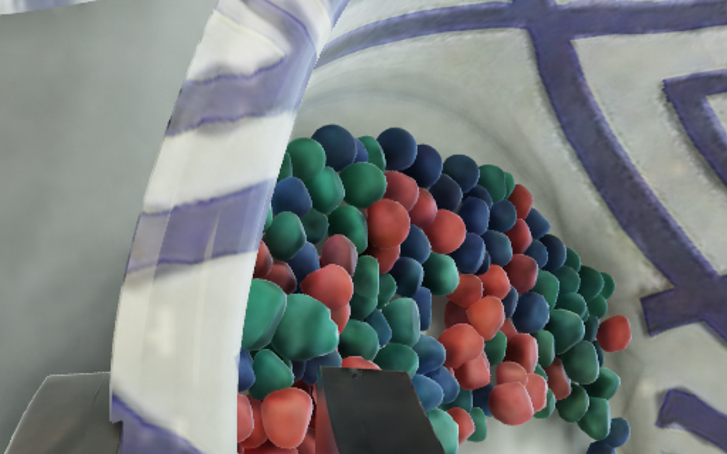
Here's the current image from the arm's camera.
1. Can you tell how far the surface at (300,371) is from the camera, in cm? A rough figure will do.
14 centimeters
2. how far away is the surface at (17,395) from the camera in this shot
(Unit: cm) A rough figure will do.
12 centimeters
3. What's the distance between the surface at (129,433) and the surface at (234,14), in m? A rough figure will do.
0.03 meters
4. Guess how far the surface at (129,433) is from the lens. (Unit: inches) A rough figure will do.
3 inches
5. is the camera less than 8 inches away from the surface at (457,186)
yes
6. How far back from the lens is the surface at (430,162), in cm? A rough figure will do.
16 centimeters
